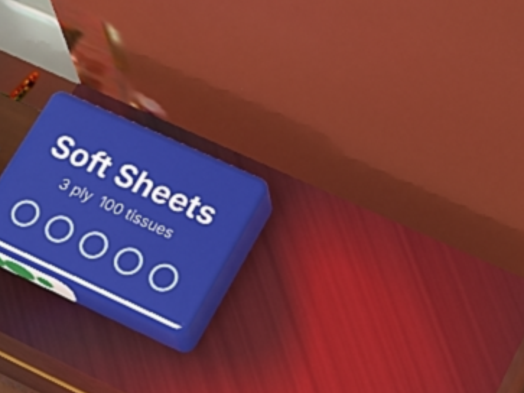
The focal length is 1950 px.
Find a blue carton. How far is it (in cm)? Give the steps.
Position in the image: (133, 265)
Opposite edges: (8, 164), (237, 273)
Span in the image = √((237 - 8)² + (273 - 164)²) = 254 px
Real span ≈ 16.2 cm
Depth = focal length · real span / span in the image = 1950 · 16.2 / 254 = 124.4 cm
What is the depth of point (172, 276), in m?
1.189
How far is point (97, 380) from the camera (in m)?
1.206
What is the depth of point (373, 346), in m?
1.198
